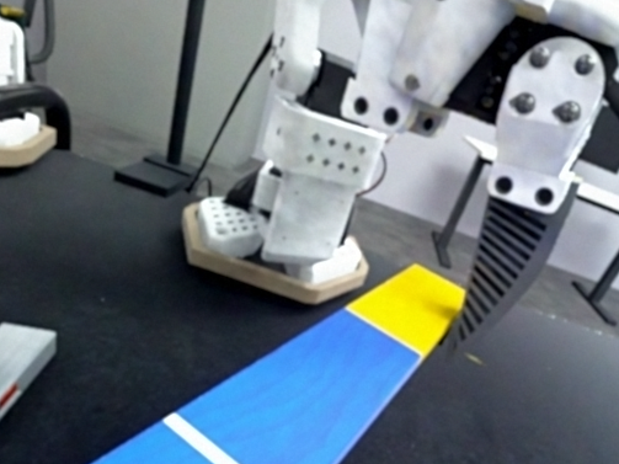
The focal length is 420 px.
In the real scene, the spot at <294, 309> and the spot at <293, 374> are separated by 17.1 centimeters, point to point.
Seen from the camera, the spot at <294, 309> lies at a depth of 25.7 centimeters.
The range from the camera to the spot at <256, 241> is 27.9 centimeters.
Of the spot at <438, 36> and the spot at <28, 374>, the one in front from the camera's view is the spot at <438, 36>.
In camera coordinates, the spot at <293, 374> has a depth of 8.7 centimeters.
The picture puts the spot at <576, 403> at a depth of 23.7 centimeters.
Between the spot at <438, 36> and the spot at <28, 374>, the distance is 17.5 centimeters.
From where the picture was taken, the spot at <532, 411> is about 21.8 centimeters away.
